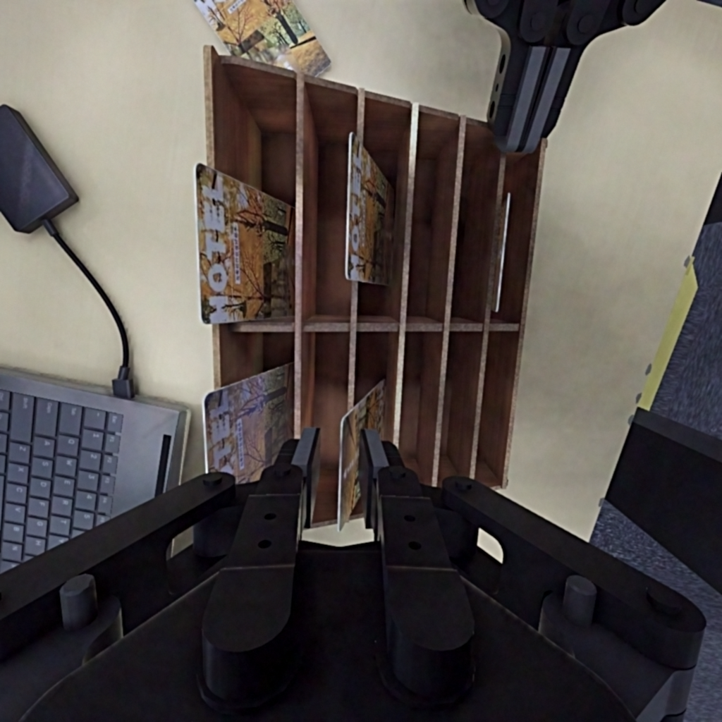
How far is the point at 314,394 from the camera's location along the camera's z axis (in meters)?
0.231

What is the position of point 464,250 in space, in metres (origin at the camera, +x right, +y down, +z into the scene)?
(0.067, -0.071, 0.242)

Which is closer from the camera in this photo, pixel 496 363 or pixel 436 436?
pixel 436 436

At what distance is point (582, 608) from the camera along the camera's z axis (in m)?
0.070

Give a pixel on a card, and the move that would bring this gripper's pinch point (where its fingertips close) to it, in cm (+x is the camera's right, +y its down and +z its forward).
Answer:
[246,277], offset (-3.9, -7.3, 0.5)

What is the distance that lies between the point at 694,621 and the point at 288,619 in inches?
2.71

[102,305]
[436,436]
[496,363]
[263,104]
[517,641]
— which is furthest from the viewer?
[102,305]

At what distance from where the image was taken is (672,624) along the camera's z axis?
6.4cm

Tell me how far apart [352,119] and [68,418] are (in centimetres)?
28.9

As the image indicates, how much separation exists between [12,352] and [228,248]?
26.6cm

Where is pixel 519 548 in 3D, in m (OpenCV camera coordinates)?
(0.036, 0.043, 0.086)

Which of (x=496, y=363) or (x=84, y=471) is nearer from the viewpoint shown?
(x=496, y=363)

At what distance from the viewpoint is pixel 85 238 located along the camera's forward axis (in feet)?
0.905

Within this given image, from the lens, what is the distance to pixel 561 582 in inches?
3.06

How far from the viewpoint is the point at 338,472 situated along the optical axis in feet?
0.776

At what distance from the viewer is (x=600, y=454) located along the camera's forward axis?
0.315 meters

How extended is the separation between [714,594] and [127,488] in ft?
5.665

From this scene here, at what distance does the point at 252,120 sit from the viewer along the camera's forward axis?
17.8 cm
